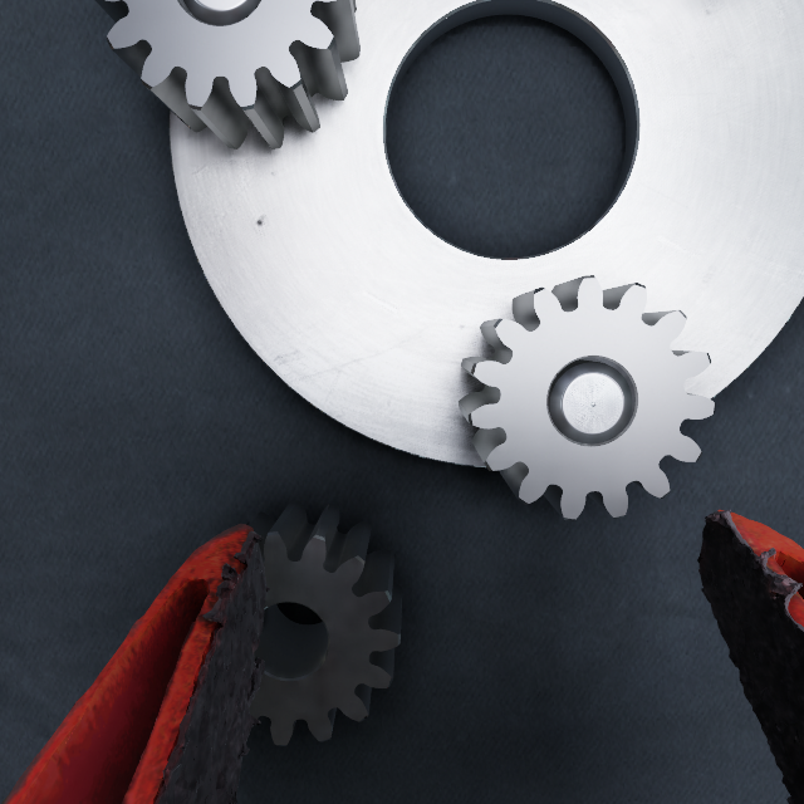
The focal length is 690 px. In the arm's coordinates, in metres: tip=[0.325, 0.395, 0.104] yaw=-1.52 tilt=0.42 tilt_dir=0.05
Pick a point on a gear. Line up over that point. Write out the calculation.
Gear: at (506, 411)
Going straight down, the gripper lands at: (454, 481)
Gap right in the image ≈ 0.007 m
Gap up in the image ≈ 0.019 m
Image right, in the arm's axes = (cos(yaw), sin(yaw)) = (cos(-1.52), sin(-1.52)) = (0.051, -0.999)
Image up, in the arm's axes = (-sin(yaw), cos(yaw)) = (0.999, 0.051)
Move = gap right · image right + gap up · image up = 0.007 · (0.051, -0.999) + 0.019 · (0.999, 0.051) = (0.019, -0.006) m
Target = tip + move = (0.325, 0.395) + (0.019, -0.006) = (0.344, 0.389) m
Distance to move = √(0.019² + (-0.006)²) = 0.01992 m
Lined up already (within 0.02 m)? 0.01992 < 0.02, so yes
